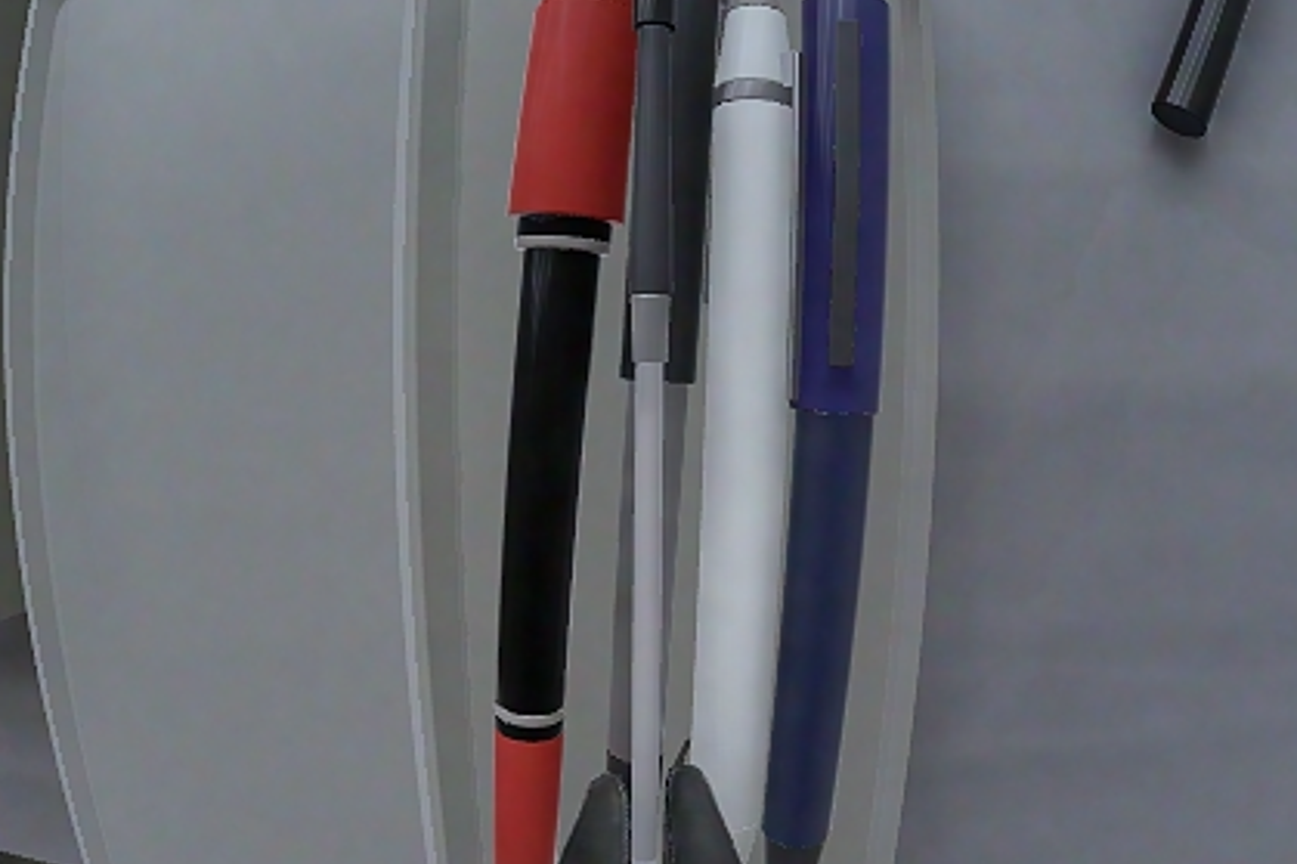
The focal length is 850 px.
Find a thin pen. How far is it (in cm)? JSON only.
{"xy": [645, 716], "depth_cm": 10.4}
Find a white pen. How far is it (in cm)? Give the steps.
Position in the image: (735, 682)
Opposite edges: (706, 399), (797, 402)
Size in the image = √((797 − 706)² + (402 − 399)²) = 91 px
Physical size ≈ 1.2 cm
Depth = focal length × physical size / size in the image = 850 × 1.2 / 91 = 11.2 cm
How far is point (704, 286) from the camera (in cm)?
11.3
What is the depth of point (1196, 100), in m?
0.092
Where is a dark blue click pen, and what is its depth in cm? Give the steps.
Position in the image: (828, 366)
Opposite edges: (792, 443), (872, 446)
Size in the image = √((872 − 792)² + (446 − 443)²) = 80 px
Physical size ≈ 1.0 cm
Depth = focal length × physical size / size in the image = 850 × 1.0 / 80 = 10.6 cm
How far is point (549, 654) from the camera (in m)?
0.118
